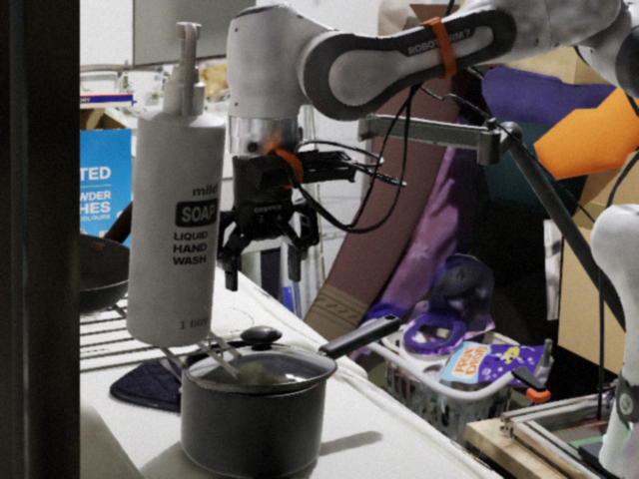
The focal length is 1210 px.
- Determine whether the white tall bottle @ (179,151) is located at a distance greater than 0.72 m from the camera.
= yes
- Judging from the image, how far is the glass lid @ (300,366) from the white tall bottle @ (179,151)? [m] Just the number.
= 0.51
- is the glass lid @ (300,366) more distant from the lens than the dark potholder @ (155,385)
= no
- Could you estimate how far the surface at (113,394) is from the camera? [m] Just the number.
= 1.72
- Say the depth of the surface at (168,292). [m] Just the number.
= 1.08
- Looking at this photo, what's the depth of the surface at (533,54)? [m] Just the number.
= 1.48
